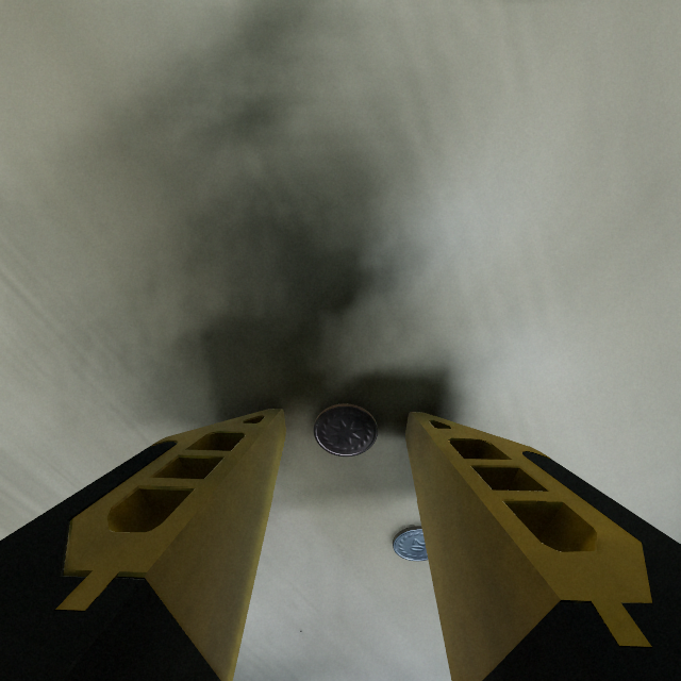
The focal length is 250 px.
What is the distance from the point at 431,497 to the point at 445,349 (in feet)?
0.144

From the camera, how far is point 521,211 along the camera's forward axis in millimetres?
67

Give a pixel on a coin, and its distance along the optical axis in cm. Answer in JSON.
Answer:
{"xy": [338, 439], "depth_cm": 9.5}

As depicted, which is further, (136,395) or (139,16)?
(136,395)

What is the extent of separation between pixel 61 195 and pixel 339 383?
3.85 inches

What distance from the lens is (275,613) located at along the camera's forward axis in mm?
150

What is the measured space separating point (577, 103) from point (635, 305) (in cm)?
5.9

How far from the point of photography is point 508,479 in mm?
58

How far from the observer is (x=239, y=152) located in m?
0.064

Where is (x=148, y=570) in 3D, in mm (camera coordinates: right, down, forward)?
(-25, 30, 33)

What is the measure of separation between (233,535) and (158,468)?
0.074 feet

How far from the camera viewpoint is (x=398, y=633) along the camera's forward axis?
0.154 m

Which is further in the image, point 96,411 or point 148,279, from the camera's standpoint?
point 96,411

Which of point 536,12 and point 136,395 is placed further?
point 136,395

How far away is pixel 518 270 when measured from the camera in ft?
0.238

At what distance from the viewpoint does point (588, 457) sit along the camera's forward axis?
0.319 ft

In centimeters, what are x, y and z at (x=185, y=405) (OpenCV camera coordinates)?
(-5.9, 2.5, 9.5)

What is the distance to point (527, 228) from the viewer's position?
0.068 m
